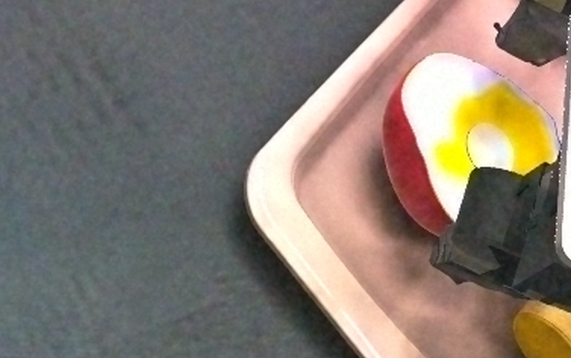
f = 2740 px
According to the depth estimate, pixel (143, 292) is 72.1 cm from the camera.
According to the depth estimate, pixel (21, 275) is 71.0 cm from the camera.
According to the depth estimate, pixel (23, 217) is 71.6 cm from the camera.
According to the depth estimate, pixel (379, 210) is 75.2 cm from the camera.
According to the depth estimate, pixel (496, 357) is 75.1 cm from the camera.
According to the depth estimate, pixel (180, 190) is 73.5 cm from the camera.
